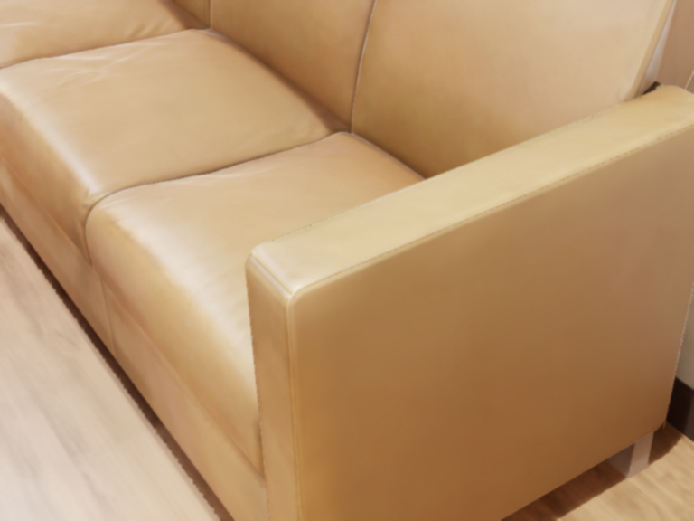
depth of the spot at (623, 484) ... 1.77 m
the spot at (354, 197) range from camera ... 1.69 m
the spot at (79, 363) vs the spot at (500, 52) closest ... the spot at (500, 52)
